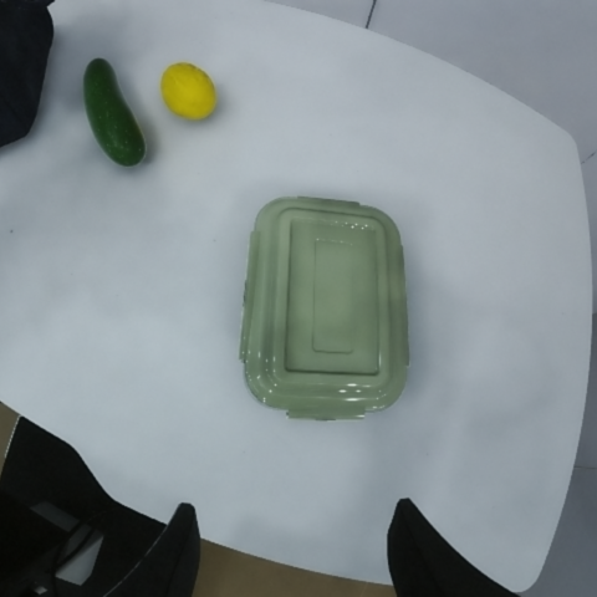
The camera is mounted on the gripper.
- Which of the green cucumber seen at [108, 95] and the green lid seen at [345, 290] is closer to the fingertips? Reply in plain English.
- The green lid.
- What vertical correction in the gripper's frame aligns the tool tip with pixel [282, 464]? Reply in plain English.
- The TCP, moving up or down in the tool frame to center on pixel [282, 464], needs to go 75 mm down.
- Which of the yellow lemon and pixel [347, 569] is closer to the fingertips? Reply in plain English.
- Pixel [347, 569].
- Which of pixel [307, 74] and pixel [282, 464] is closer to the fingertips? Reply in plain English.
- Pixel [282, 464].
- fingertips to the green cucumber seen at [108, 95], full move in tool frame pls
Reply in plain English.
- You'd move 156 mm to the left, 210 mm up and 230 mm forward.
